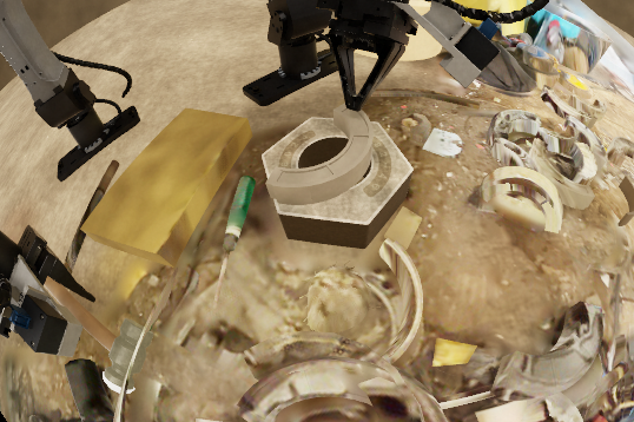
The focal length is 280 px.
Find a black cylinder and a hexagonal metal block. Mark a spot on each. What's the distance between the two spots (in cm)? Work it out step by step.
Black cylinder: at (84, 374), depth ~ 13.8 cm
Hexagonal metal block: at (309, 224), depth ~ 23.5 cm
Difference across the image ~ 25.1 cm
Depth difference = 23.5 - 13.8 = 9.7 cm
Total distance = sqrt(difference across the image**2 + depth difference**2) = sqrt(25.1**2 + 9.7**2) = 26.9 cm
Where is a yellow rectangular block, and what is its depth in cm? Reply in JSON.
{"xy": [134, 211], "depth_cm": 25.0}
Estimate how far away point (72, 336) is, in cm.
11.3
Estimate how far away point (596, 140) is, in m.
0.314
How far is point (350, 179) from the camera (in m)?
0.234
